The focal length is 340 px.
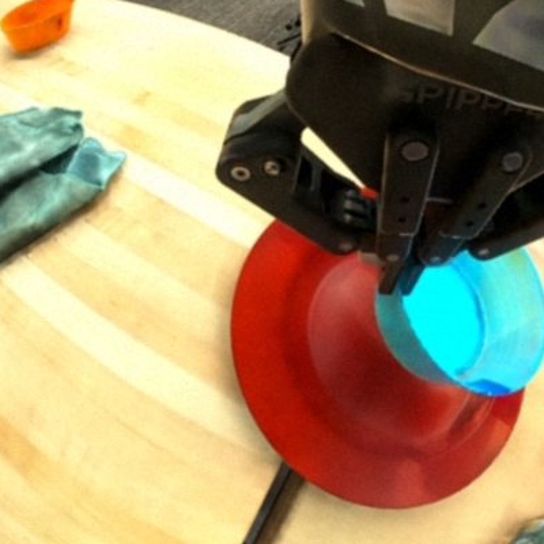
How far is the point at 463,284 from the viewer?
0.696ft

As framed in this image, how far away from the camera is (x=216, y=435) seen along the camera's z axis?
0.661ft

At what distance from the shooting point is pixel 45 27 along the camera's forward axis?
298 millimetres

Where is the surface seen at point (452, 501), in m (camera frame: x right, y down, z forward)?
(0.137, 0.185, 0.199)

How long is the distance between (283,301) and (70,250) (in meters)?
0.169

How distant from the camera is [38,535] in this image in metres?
0.143

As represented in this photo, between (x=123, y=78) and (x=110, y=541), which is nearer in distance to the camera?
(x=110, y=541)

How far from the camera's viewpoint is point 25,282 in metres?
0.215

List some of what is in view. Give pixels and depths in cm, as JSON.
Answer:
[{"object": "orange bowl", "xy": [51, 19], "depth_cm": 29.3}, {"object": "teal cloth", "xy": [29, 169], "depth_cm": 21.9}]

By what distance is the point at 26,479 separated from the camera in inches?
6.25

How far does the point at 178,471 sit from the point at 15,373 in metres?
0.134

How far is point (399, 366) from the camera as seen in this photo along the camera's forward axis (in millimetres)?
237

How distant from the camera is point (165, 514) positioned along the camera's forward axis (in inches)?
6.77

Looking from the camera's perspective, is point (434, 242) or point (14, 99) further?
point (14, 99)

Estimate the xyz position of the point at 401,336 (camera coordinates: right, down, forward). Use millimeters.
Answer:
(63, 32, 155)

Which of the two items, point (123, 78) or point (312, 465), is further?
point (123, 78)

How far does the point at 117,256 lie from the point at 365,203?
194mm

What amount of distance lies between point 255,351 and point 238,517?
113 mm
